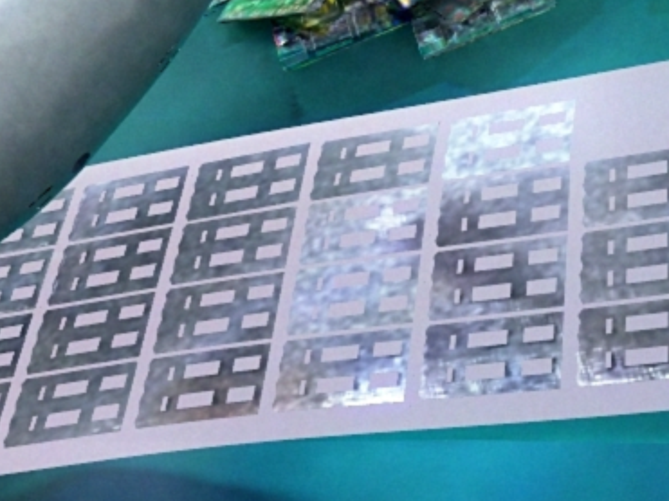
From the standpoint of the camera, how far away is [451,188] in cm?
73.1

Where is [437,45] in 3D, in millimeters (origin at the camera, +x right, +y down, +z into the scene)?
(48, -95, 803)

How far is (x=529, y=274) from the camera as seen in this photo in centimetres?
67.9

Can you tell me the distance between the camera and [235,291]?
29.03 inches

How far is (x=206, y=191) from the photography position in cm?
79.2

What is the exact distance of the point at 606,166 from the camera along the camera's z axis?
2.313 feet

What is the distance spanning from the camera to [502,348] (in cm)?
65.7

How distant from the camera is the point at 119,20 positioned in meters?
0.643

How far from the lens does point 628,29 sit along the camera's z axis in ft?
2.508

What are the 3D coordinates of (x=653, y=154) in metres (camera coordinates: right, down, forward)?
(0.129, -0.039, 0.700)

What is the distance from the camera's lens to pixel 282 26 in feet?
2.792
